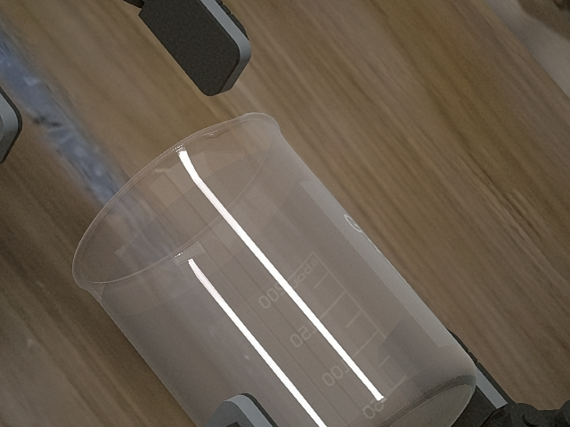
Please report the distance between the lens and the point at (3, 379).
801 mm.
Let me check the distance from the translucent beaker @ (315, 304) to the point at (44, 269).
277 mm.
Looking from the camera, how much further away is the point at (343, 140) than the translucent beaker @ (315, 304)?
386 mm.
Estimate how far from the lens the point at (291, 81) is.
980 mm.
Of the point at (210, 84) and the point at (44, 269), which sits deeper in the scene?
The point at (44, 269).
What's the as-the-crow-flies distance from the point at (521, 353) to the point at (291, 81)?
157 mm.
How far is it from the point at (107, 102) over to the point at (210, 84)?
245 mm.
